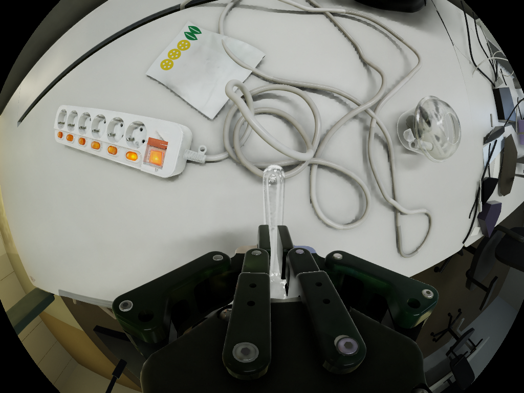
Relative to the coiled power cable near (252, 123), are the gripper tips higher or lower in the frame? lower
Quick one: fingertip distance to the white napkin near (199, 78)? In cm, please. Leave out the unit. 24.0
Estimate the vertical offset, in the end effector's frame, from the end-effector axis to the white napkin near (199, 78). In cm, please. up: 17.0
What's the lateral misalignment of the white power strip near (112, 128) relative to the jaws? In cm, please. left: 23.7
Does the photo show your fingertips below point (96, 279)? no
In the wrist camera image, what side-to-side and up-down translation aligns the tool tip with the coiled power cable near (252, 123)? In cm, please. left: 1.6, up: 8.6
